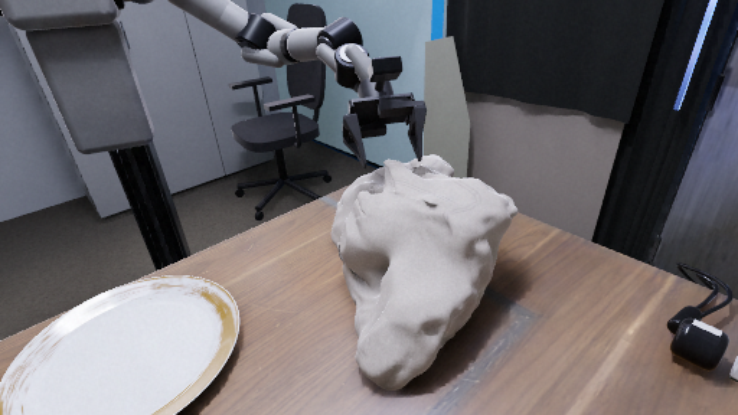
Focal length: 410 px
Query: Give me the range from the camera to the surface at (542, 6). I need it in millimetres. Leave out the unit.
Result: 1572
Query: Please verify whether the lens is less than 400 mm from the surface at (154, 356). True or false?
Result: false
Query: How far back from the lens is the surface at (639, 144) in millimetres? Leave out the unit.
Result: 1573
